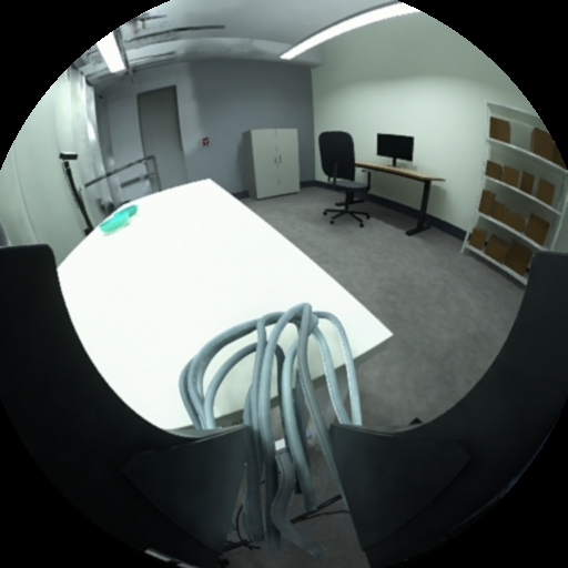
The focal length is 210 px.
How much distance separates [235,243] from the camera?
16.20 inches

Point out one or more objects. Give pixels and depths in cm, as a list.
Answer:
- teal bowl (111,226): 61.9 cm
- coiled grey cable (253,412): 10.2 cm

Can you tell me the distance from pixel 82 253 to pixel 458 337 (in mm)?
1937

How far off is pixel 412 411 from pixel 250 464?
3.257 feet

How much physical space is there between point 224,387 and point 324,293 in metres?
0.168

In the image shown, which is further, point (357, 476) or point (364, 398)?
point (364, 398)

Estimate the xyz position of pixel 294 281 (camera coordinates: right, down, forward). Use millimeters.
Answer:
(15, -4, 297)

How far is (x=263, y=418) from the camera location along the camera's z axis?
0.095 m

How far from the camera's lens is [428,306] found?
122.2cm

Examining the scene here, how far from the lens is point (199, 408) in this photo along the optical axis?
104mm

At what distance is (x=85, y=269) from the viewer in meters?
0.400

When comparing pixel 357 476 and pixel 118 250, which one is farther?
pixel 118 250

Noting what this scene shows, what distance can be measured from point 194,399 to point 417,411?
1.021 meters

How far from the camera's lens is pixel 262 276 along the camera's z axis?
12.23 inches

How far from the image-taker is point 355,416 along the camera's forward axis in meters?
0.114

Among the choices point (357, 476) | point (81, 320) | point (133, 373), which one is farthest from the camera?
point (81, 320)

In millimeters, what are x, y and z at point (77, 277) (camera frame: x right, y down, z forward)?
(-549, -16, 366)

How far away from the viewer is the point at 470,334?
96.9cm
